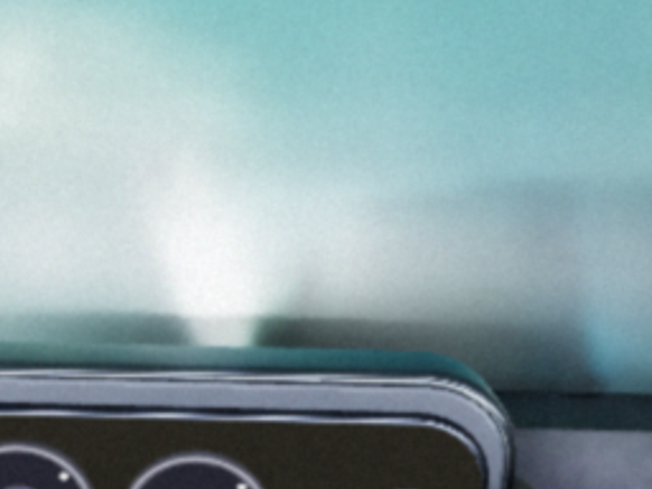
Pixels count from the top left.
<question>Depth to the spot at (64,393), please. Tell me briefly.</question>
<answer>Close to 9.1 cm.</answer>
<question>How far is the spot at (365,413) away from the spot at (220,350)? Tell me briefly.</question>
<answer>Close to 1.8 cm.</answer>
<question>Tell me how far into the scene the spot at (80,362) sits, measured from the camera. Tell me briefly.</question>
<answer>The camera is 9.2 cm from the spot at (80,362).</answer>
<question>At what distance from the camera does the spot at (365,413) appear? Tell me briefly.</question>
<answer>That's 9.5 cm.</answer>
